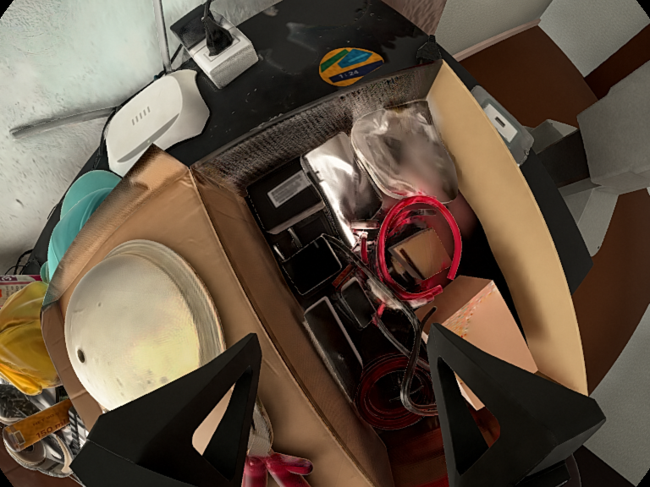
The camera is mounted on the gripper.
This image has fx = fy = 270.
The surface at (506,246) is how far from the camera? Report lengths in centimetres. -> 21.7 centimetres.
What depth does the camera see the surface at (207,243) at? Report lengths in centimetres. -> 16.7 centimetres.
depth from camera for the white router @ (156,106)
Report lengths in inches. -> 11.4 inches.
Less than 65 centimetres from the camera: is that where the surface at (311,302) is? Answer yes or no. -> Yes.
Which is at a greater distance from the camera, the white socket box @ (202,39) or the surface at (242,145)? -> The white socket box @ (202,39).
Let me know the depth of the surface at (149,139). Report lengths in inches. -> 11.6 inches.
